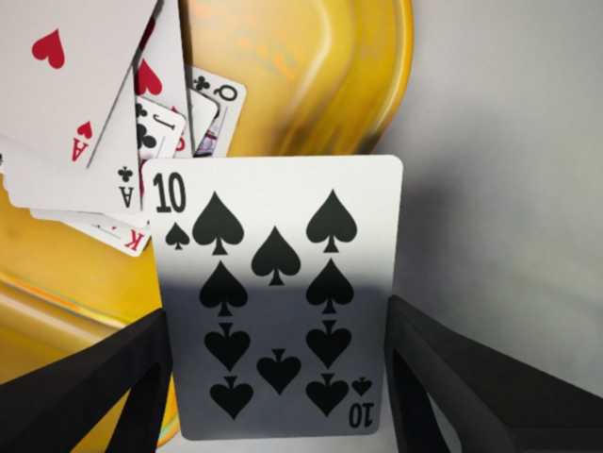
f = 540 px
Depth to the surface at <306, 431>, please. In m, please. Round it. 0.16 meters
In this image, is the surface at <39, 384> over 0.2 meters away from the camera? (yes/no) no
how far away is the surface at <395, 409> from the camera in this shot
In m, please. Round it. 0.13 meters
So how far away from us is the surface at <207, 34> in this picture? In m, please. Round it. 0.22 meters
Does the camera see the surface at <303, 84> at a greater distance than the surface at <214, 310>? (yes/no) yes
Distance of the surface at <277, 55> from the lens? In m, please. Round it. 0.23 meters
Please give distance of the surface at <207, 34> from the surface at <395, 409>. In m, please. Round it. 0.17 meters
